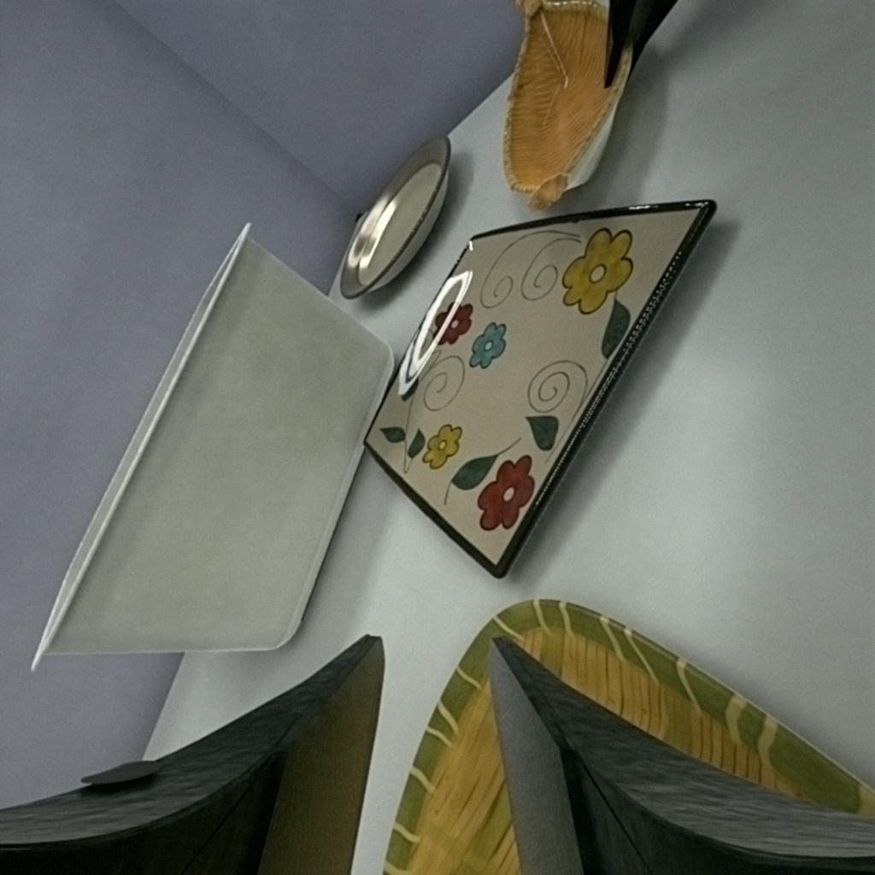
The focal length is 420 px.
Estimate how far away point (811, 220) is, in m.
0.178
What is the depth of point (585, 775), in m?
0.048
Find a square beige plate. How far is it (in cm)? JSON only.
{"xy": [515, 392], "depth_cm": 26.6}
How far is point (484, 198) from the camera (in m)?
0.422
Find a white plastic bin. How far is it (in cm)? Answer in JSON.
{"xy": [214, 460], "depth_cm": 31.1}
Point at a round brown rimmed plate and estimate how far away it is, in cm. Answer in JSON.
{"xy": [420, 200], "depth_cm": 54.1}
